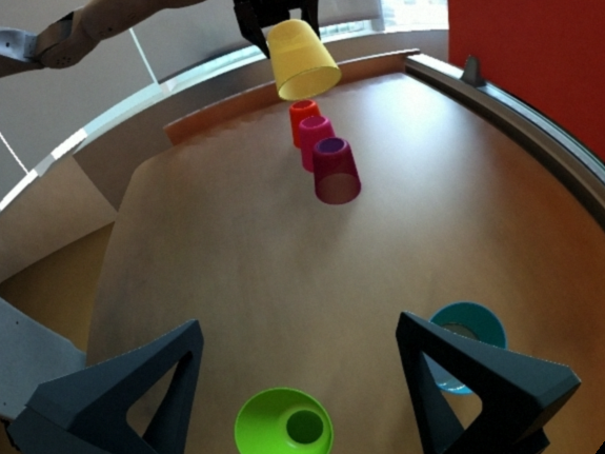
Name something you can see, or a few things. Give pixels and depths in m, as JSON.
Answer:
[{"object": "yellow plastic cup", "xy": [305, 74], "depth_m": 0.294}, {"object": "purple plastic cup", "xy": [339, 162], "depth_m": 0.348}, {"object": "green plastic cup", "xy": [262, 437], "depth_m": 0.183}]

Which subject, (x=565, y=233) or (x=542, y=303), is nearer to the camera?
(x=542, y=303)

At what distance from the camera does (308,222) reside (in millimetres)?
389

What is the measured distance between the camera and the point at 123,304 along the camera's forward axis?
0.363 m

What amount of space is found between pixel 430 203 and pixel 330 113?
1.189ft

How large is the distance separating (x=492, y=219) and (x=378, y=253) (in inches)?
7.36

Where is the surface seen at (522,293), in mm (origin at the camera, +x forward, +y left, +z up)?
(237, -274, -85)

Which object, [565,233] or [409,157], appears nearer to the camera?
[565,233]

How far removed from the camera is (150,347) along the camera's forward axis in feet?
0.228

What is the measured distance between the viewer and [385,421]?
0.201 m

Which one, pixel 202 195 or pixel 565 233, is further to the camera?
pixel 202 195

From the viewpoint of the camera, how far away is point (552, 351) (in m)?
0.179

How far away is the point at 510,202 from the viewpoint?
32.0 centimetres

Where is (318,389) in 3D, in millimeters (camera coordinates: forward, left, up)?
(239, -17, -172)

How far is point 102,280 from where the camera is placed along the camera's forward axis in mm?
411

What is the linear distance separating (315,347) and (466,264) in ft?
0.698

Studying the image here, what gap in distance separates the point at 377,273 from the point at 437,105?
479mm

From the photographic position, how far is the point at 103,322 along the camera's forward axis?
0.346m
